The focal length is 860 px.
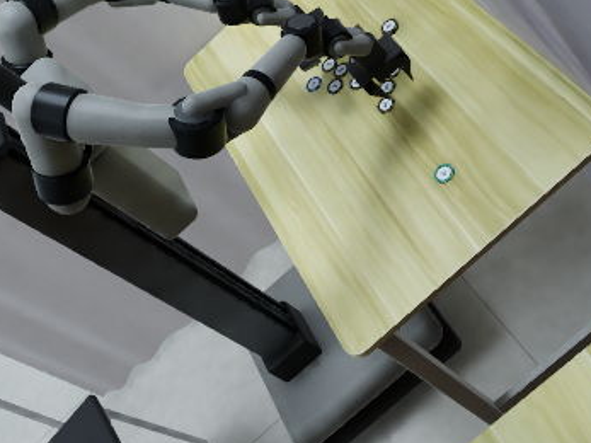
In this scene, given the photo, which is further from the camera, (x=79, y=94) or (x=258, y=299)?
(x=258, y=299)

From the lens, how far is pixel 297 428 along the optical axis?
2.147m

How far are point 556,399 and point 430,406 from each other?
97.1 centimetres

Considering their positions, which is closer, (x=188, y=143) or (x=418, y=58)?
(x=188, y=143)

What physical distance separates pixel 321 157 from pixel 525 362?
778 mm

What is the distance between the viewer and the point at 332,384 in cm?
214.4

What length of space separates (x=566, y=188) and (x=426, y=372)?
832mm

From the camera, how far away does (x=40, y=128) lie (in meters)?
1.342

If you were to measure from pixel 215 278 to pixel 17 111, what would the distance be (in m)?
0.709

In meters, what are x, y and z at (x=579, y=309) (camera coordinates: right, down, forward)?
(0.689, 0.212, 2.072)

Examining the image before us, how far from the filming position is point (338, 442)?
7.154 ft

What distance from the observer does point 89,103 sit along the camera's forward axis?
4.330ft

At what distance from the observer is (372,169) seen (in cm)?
164.5

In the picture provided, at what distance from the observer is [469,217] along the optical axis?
57.77 inches

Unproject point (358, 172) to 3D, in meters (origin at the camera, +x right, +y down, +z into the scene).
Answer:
(0.123, -0.095, 1.661)

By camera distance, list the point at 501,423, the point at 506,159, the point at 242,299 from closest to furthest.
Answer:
the point at 501,423, the point at 506,159, the point at 242,299

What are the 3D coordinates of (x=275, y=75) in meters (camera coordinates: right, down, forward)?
(-0.033, -0.236, 1.380)

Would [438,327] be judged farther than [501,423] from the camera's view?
Yes

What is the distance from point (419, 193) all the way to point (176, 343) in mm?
1468

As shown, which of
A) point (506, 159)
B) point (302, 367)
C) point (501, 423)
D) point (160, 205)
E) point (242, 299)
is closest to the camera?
point (501, 423)

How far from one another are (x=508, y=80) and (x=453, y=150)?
0.538ft

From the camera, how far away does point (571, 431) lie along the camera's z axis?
1.209 meters

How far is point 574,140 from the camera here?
141.4 cm
